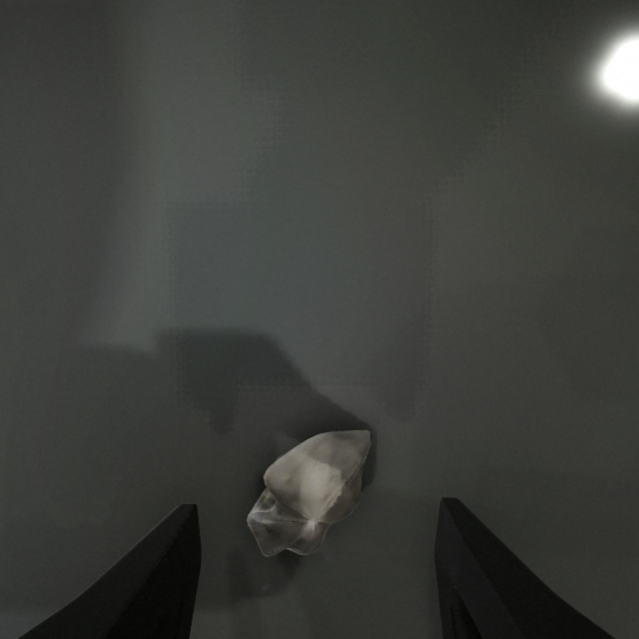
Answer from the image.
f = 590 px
Per the wrist feed, pointing the jaws at the spot at pixel 66,584 needs a move down.
Per the wrist feed, pointing the jaws at the spot at pixel 481,323 needs a move up.
Measured at the fingertips, my distance to the spot at pixel 594,461 is 0.065 meters.
The side offset from the fingertips to the spot at pixel 66,584 works out to 0.061 meters to the left.
Measured along the approach axis, the fingertips are short of the spot at pixel 481,323 by 0.024 meters.
